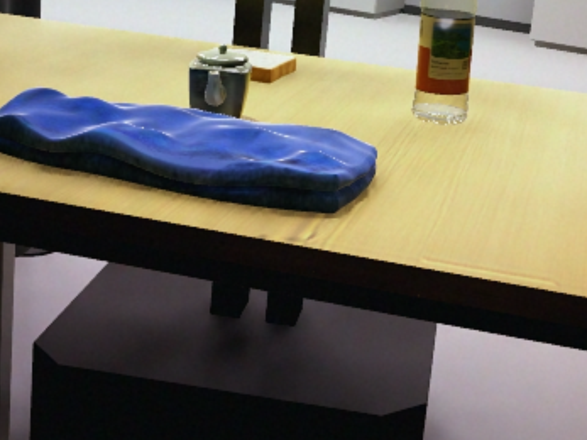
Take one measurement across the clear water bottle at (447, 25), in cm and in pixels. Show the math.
Actual size: about 6.0 cm
Opposite edges: (419, 23), (473, 28)
Size in the image = sqrt((473 - 419)^2 + (28 - 23)^2) = 54 px
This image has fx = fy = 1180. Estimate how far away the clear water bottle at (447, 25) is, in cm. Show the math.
Distance = focal length * actual size / size in the image = 1180 * 6.0 / 54 = 131.1 cm
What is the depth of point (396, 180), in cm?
111.1
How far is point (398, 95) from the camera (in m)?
1.481
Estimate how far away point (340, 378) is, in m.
1.778
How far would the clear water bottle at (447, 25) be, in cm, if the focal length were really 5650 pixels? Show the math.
Distance = focal length * actual size / size in the image = 5650 * 6.0 / 54 = 627.8 cm
